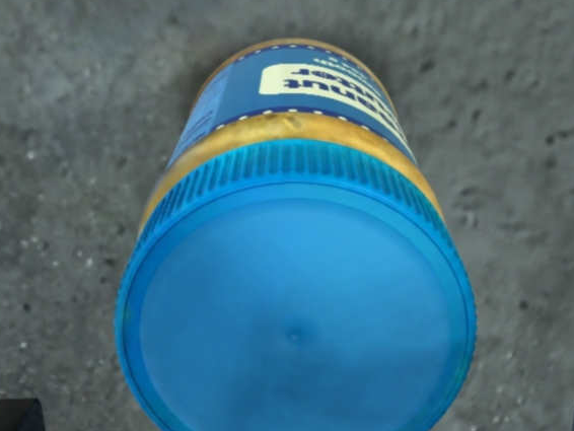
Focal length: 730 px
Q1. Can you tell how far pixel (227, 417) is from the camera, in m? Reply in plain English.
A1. Pixel (227, 417) sits 0.152 m from the camera.

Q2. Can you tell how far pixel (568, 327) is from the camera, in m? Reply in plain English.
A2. Pixel (568, 327) sits 0.294 m from the camera.

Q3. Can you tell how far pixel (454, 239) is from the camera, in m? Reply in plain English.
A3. Pixel (454, 239) sits 0.279 m from the camera.

